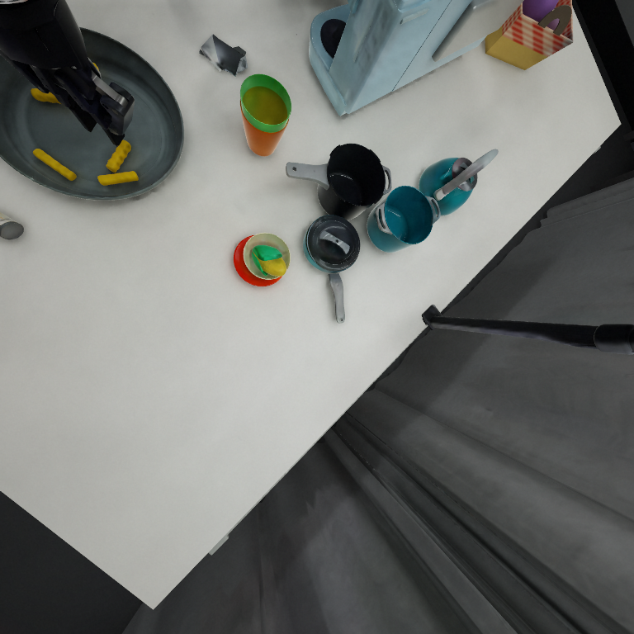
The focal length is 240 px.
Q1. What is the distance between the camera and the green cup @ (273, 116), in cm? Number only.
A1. 43.0

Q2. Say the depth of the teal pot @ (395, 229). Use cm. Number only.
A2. 55.0

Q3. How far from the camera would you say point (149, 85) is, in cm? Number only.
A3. 39.7

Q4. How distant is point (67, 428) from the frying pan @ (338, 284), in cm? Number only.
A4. 49.6

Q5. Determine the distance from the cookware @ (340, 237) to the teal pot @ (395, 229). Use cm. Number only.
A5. 15.5

